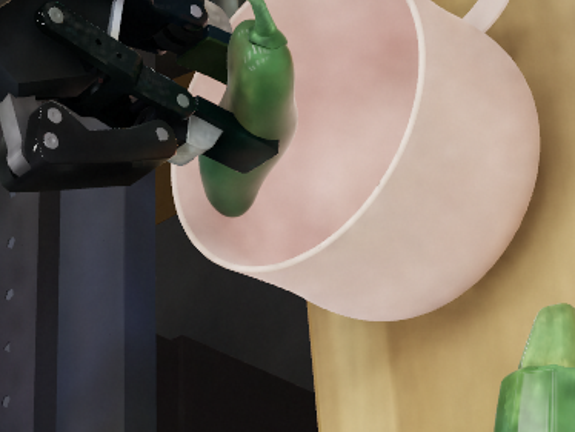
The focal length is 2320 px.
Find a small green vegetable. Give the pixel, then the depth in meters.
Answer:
(262, 54), 0.801 meters

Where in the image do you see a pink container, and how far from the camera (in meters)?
(351, 191), 0.946 meters

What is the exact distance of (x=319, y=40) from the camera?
0.922 m

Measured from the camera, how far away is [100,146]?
0.780 meters

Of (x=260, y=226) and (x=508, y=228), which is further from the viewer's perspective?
(x=260, y=226)

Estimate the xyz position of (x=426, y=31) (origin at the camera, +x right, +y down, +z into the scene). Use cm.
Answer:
(5.0, -6.6, 82.9)

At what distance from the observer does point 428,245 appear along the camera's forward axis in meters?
0.842

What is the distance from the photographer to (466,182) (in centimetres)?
83.8

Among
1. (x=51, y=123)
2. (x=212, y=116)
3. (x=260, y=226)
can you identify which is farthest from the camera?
(x=260, y=226)

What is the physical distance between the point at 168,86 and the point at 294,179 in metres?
0.143

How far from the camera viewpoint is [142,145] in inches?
31.15

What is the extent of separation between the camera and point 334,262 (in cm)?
83.3

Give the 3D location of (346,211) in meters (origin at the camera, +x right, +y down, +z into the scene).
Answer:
(0.024, -0.002, 0.943)

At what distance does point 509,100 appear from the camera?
2.814 feet

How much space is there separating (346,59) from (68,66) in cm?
17.5

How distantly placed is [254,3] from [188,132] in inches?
2.12

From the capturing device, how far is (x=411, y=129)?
0.813m

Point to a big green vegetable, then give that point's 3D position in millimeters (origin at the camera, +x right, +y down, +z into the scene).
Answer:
(549, 402), at (89, 63, 794)

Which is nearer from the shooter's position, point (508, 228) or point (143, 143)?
point (143, 143)
